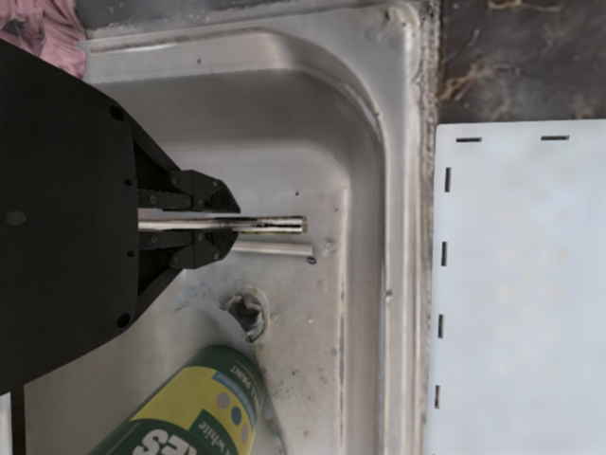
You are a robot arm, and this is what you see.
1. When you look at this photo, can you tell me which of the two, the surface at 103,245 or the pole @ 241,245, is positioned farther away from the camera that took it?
pole @ 241,245
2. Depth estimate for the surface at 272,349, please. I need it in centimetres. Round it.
31
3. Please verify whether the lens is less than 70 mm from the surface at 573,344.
No
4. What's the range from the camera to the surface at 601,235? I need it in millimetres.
129
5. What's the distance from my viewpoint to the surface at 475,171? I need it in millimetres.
137
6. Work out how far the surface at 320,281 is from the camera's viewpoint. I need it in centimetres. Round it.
29
